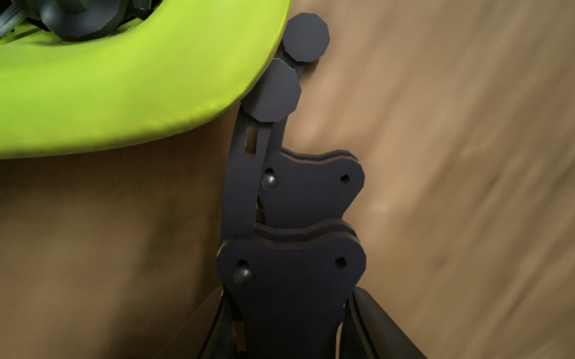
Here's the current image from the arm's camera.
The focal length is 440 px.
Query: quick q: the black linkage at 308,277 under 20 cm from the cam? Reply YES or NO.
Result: YES
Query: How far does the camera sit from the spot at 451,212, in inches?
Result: Maybe 4.8 in.
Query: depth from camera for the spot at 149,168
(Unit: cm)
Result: Maybe 12.0 cm.
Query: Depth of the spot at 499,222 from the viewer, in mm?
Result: The depth is 122 mm.
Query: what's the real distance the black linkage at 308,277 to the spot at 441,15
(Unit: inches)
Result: ~2.8 in
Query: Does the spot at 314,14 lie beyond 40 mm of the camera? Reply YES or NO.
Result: YES
